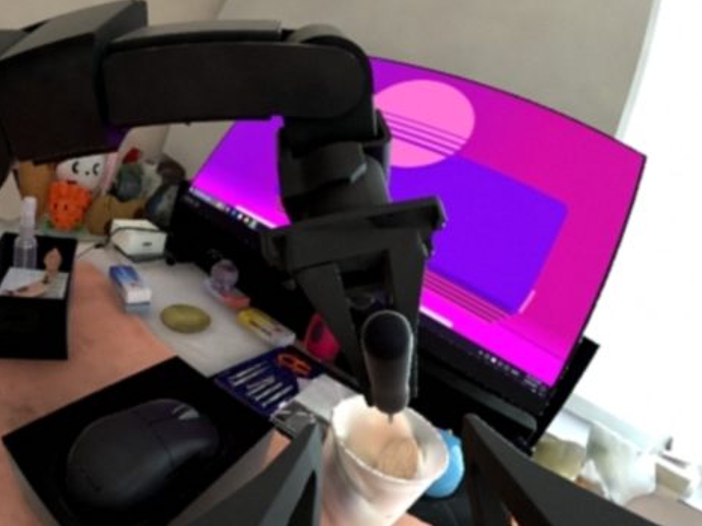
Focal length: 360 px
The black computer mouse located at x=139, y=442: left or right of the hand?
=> left
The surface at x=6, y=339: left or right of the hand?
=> left
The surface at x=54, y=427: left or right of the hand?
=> left
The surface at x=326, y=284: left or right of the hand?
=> left
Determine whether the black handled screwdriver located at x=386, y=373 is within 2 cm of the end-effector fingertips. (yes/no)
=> No.
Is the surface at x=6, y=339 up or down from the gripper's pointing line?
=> Down.
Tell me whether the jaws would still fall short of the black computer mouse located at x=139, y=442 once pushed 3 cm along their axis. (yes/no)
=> Yes.
